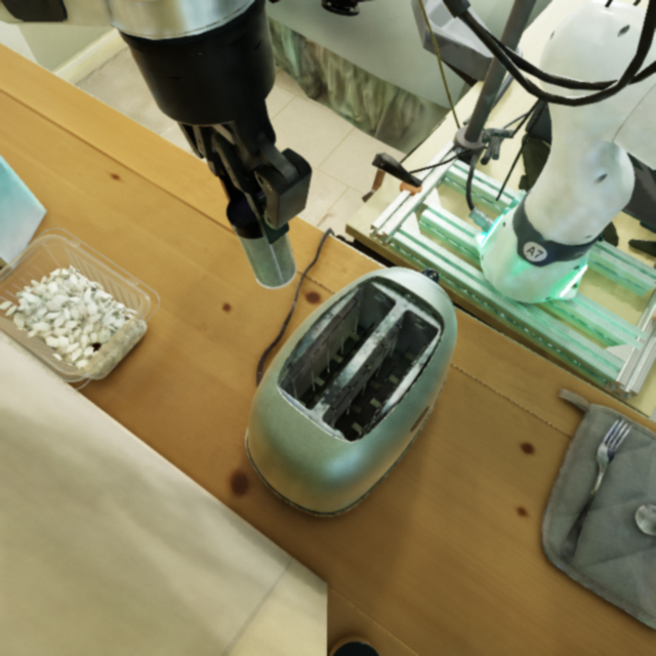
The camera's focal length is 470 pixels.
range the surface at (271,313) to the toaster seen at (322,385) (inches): 7.1
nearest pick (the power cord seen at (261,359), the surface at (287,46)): power cord seen at (261,359)
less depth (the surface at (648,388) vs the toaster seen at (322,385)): toaster seen at (322,385)
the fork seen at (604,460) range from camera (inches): 22.8
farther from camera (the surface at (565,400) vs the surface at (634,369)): surface at (634,369)
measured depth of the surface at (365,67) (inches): 72.9
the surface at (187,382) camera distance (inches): 24.3
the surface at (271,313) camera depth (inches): 26.1
